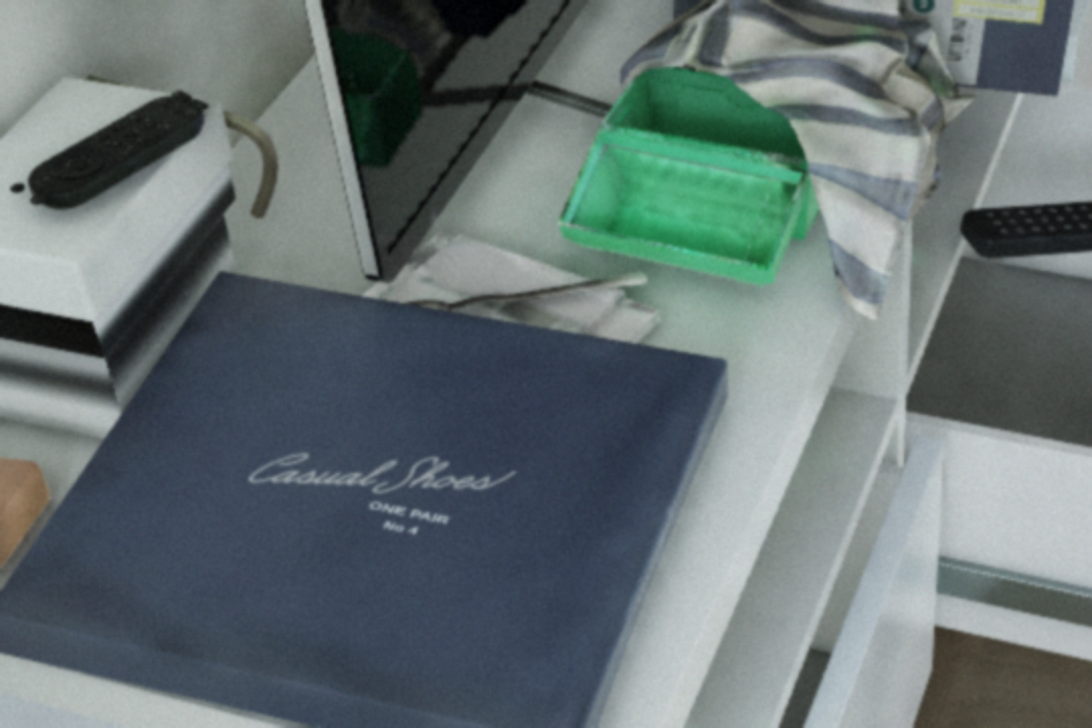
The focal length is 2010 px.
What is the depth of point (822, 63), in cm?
125.0
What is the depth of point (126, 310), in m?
1.106
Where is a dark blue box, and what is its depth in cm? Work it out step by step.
Pixel: (512, 494)
Opposite edges: (85, 467), (657, 566)
Span in the image = √((657 − 85)² + (566 − 467)²) = 581 px
Physical span ≈ 31.4 cm
Depth = focal length × physical span / span in the image = 2010 × 31.4 / 581 = 108.6 cm
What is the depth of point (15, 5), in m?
1.145
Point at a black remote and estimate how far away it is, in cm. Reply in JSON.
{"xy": [71, 191], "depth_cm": 107.1}
